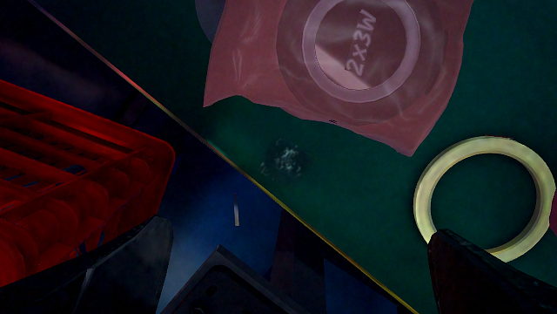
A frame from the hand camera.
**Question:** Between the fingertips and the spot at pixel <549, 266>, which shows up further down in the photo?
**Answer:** The spot at pixel <549, 266>

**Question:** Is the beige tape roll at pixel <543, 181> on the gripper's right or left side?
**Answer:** Right

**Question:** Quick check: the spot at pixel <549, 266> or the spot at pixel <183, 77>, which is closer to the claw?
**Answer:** The spot at pixel <183, 77>

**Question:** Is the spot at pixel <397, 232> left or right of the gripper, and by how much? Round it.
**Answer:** 8 cm right

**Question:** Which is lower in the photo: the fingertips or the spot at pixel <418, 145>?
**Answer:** The fingertips

